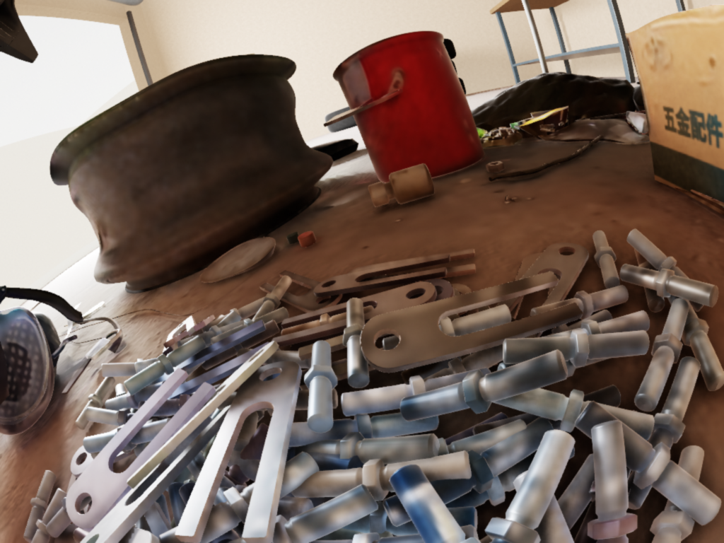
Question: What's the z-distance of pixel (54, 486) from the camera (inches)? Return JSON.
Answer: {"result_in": 4.4}

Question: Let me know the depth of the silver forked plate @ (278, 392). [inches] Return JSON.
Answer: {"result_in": 4.5}

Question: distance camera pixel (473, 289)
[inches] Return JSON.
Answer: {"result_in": 6.8}

